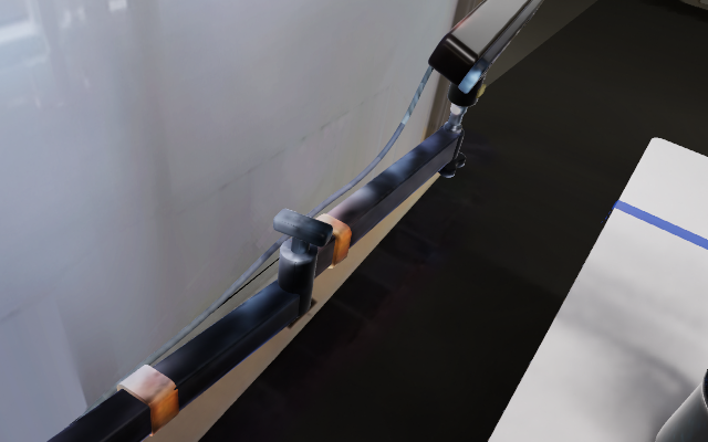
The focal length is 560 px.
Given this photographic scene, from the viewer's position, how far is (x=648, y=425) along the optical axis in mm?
500

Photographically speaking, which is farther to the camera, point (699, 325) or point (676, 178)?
point (676, 178)

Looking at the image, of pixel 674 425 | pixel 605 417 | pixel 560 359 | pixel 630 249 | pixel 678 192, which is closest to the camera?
pixel 674 425

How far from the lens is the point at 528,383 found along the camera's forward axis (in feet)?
1.693

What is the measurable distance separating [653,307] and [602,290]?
5.5 cm

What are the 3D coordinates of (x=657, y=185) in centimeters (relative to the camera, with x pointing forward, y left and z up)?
(81.2, -43.7, 5.2)

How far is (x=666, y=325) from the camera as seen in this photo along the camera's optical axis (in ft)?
1.964

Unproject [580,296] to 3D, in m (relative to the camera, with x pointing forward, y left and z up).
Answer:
(0.613, -0.246, -0.082)

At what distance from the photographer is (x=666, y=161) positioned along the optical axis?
0.868 m

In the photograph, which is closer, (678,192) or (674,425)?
(674,425)

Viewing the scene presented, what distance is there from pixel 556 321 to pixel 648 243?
0.701 feet

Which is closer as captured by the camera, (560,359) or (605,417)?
(605,417)

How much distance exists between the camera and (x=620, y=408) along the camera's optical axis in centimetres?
51.0

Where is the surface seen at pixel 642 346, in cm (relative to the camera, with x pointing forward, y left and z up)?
(57.1, -29.2, -12.7)

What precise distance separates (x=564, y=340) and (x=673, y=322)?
13.9 centimetres

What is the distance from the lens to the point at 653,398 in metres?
0.524

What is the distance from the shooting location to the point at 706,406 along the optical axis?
419 mm

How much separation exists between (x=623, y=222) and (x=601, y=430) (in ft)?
1.077

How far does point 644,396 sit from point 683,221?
32.6 cm

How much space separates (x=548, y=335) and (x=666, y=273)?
0.679 ft

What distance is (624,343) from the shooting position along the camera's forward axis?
1.873 ft

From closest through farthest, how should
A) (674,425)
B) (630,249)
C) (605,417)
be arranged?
(674,425) → (605,417) → (630,249)

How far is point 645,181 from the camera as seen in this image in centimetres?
81.4
